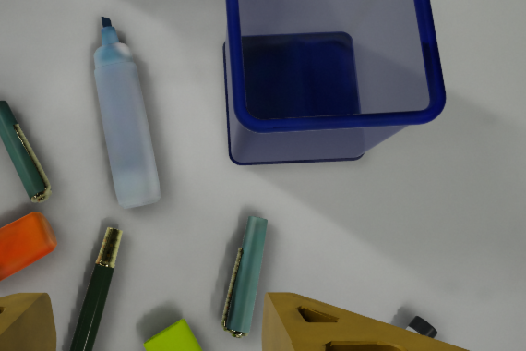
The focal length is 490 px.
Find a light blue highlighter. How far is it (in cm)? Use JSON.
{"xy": [116, 111], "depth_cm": 27.7}
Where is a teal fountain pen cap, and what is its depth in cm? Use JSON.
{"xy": [254, 255], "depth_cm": 26.3}
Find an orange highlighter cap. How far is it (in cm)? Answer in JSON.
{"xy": [5, 246], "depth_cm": 26.2}
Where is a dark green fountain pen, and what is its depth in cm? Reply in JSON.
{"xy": [107, 254], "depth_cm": 26.4}
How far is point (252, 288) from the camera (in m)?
0.26
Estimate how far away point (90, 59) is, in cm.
29.9
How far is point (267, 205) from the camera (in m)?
0.28
